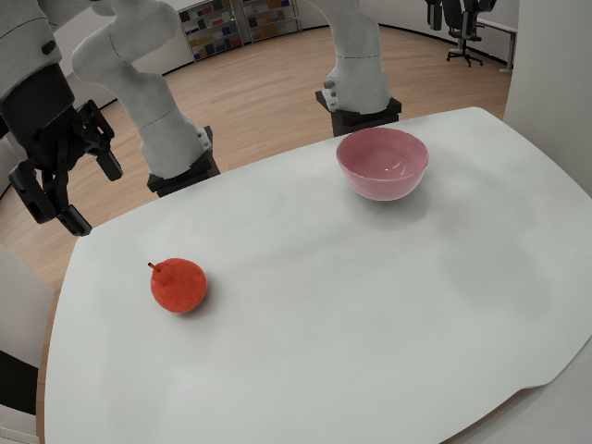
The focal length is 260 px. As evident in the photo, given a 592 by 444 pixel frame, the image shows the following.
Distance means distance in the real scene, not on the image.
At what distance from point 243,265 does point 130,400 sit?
276mm

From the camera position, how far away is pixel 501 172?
40.0 centimetres

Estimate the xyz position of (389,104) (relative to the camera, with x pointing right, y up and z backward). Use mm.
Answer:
(239, 301, -586)

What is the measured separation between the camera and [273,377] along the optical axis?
0.265 m

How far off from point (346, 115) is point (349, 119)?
1.5cm

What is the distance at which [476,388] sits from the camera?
201mm

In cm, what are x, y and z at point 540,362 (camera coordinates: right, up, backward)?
(30.6, -17.5, -18.6)

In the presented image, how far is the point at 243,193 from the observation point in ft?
1.615

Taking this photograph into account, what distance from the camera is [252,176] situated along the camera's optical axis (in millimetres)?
524

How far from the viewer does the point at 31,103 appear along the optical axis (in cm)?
11.8

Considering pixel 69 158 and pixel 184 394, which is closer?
pixel 69 158

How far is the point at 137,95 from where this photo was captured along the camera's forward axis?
16.25 inches

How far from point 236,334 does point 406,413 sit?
0.229m

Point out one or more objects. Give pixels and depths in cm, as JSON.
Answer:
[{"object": "red-orange fruit", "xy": [179, 289], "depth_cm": 31.3}, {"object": "pink bowl", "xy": [381, 158], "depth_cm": 45.4}]

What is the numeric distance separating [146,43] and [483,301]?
27.29 inches

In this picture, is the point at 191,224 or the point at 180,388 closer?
the point at 180,388

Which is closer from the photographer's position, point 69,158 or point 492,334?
point 69,158

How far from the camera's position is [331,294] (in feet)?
1.064
